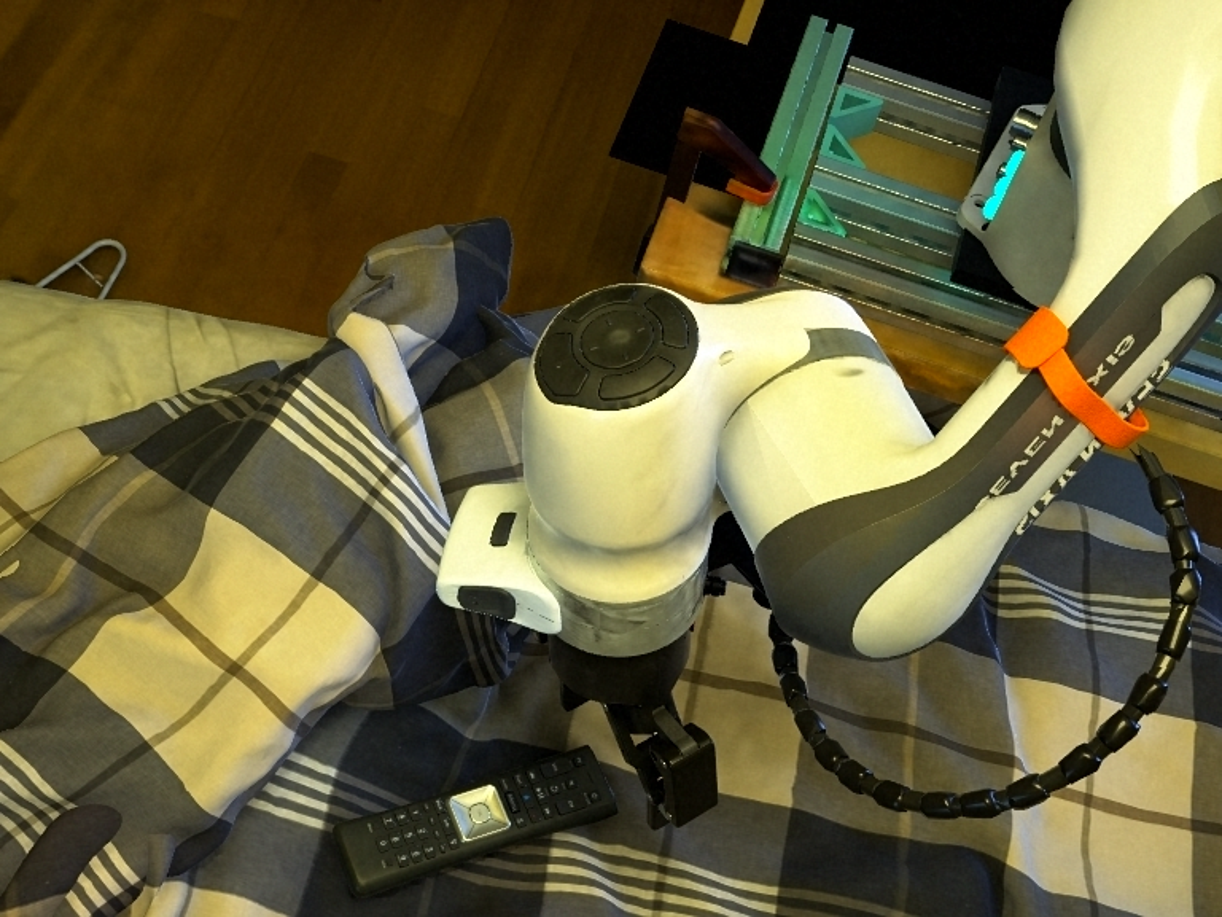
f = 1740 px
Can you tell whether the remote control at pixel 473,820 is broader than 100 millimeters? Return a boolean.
False

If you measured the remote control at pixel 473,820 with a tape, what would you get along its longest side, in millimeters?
185

